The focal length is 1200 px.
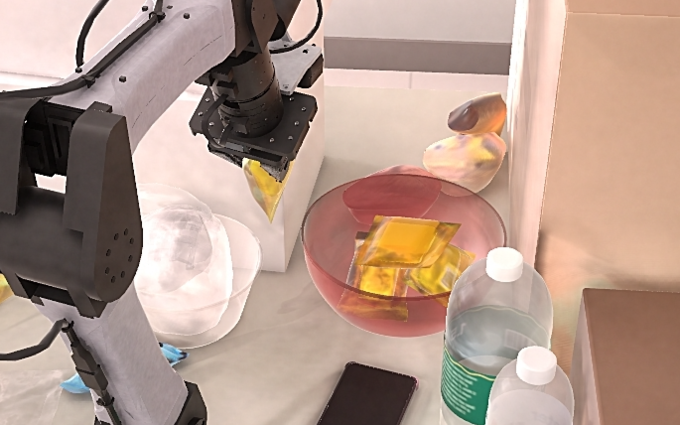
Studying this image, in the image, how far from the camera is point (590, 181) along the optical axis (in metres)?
1.02

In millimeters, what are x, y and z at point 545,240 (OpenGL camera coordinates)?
(183, -25, -1062)

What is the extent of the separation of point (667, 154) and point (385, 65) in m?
1.85

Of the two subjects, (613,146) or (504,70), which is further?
(504,70)

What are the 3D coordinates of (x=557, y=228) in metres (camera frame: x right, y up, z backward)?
(0.191, -0.014, -1.054)

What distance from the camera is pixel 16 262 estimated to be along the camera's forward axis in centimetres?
77.9

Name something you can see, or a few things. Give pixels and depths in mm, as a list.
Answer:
- snack packet [473,166]: 1467 mm
- black phone [351,416]: 1173 mm

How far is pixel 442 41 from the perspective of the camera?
2776 mm

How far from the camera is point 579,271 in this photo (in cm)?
107.9

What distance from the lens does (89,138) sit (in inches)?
29.15

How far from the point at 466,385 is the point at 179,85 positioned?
0.37 metres

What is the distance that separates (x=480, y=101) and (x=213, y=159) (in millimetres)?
391

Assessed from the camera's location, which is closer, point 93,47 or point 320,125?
point 93,47

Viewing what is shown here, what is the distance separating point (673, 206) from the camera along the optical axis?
102.8 centimetres

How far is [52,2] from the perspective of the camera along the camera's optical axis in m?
1.24

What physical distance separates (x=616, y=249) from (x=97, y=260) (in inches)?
19.72

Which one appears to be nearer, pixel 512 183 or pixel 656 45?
pixel 656 45

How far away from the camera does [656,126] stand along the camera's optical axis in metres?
0.98
